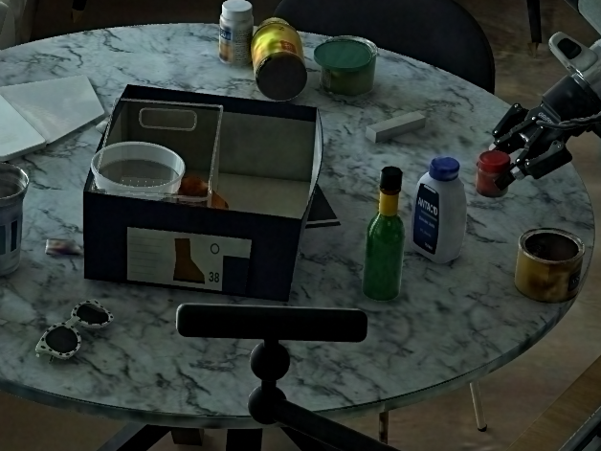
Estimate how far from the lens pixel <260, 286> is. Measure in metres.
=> Pixel <260, 286> appears at a camera distance of 2.34 m.
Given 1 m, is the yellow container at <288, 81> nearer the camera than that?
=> No.
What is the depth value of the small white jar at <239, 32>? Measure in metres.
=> The camera is separated from the small white jar at <239, 32> by 2.87 m.
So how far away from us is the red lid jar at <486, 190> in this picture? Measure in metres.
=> The picture puts the red lid jar at <486, 190> at a depth of 2.53 m.
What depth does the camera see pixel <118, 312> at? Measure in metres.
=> Relative to the camera, pixel <118, 312> sits at a depth of 2.30 m.
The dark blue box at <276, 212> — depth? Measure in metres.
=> The picture puts the dark blue box at <276, 212> at a depth of 2.53 m.
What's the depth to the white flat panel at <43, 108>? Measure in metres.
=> The white flat panel at <43, 108> appears at a camera distance of 2.74 m.
